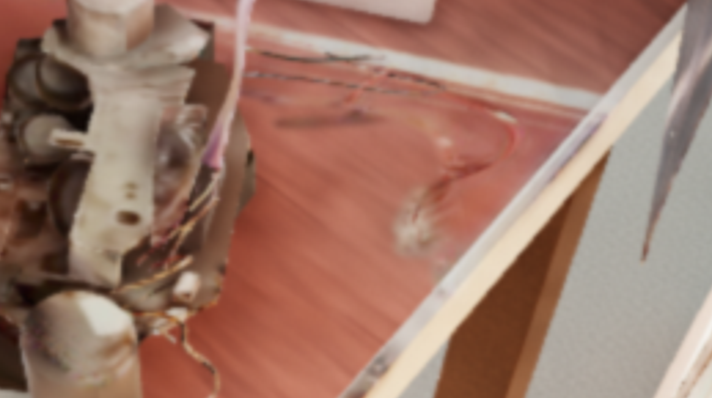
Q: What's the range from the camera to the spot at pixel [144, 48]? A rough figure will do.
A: The spot at pixel [144, 48] sits about 59 cm away.
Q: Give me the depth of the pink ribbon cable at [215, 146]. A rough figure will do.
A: Maybe 53 cm.
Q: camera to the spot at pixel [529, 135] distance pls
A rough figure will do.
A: Maybe 70 cm.
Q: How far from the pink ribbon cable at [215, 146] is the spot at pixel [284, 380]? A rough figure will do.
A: ~11 cm
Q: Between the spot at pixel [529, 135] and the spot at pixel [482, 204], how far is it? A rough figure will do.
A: The distance is about 5 cm.
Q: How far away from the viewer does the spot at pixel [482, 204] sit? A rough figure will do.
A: Looks like 67 cm.
